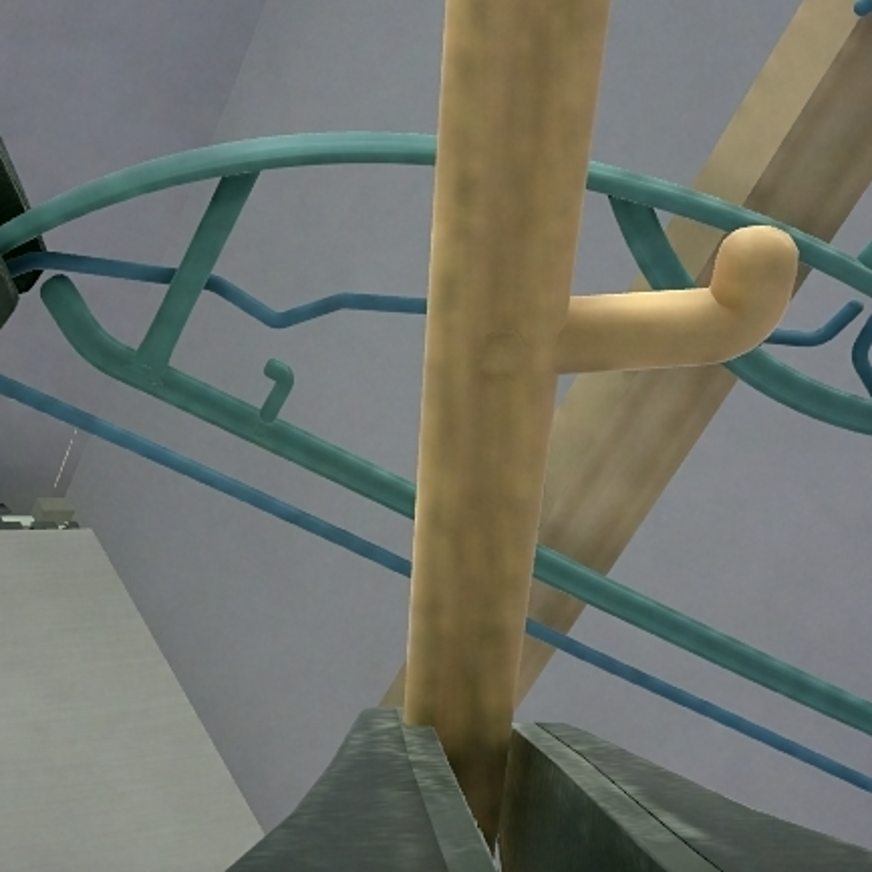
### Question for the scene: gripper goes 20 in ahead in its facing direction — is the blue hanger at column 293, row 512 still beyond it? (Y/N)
N

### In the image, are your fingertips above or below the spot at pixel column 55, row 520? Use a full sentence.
The fingertips appear below the spot at pixel column 55, row 520 in the image.

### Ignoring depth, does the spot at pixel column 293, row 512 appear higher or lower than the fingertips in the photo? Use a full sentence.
The spot at pixel column 293, row 512 is higher in the photo.

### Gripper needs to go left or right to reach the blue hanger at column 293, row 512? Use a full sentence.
With respect to the fingers, the blue hanger at column 293, row 512 is located on the left.

